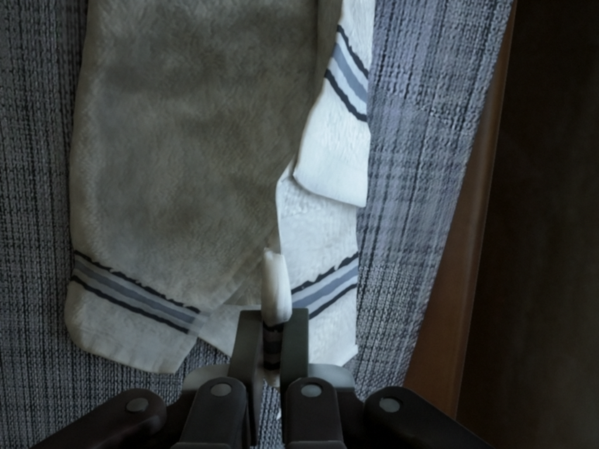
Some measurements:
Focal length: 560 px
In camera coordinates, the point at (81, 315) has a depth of twenty-eight centimetres.
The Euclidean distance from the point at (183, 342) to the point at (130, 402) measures seventeen centimetres.
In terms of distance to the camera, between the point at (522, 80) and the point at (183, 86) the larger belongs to the point at (522, 80).
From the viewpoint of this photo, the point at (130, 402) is thirteen centimetres away.
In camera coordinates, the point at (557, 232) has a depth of thirty-six centimetres.
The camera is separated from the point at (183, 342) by twenty-nine centimetres.
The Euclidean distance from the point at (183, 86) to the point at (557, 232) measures twenty-six centimetres.
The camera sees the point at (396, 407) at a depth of thirteen centimetres.
